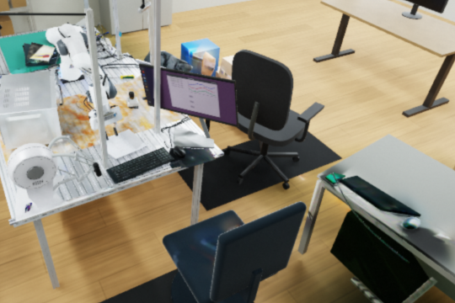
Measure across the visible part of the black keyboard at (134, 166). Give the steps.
Real span ≈ 37.1 cm
Opposite edges: (110, 177), (169, 153)
Span in pixels = √((169 - 110)² + (177 - 153)²) = 64 px
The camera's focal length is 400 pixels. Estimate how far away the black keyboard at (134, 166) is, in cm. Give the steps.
Distance from the camera = focal length · real span / span in pixels = 400 · 37.1 / 64 = 231.9 cm
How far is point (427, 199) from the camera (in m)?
2.107
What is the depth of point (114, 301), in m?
2.380
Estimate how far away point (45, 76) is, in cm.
247.7
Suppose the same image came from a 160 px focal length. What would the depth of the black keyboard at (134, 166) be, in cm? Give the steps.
Distance from the camera = focal length · real span / span in pixels = 160 · 37.1 / 64 = 92.8 cm
